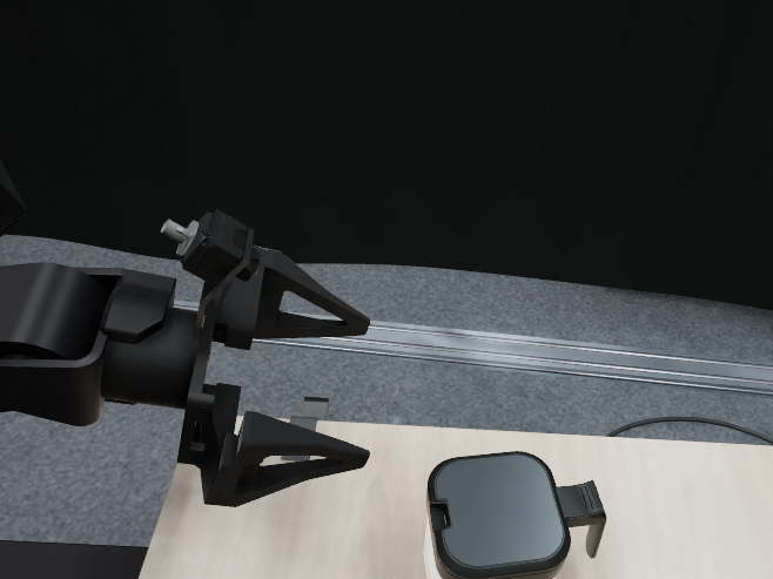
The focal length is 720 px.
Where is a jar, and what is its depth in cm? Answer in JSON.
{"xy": [516, 556], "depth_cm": 37.4}
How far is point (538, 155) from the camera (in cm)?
142.3
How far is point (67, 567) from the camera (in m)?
0.824
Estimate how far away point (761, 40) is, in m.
1.244
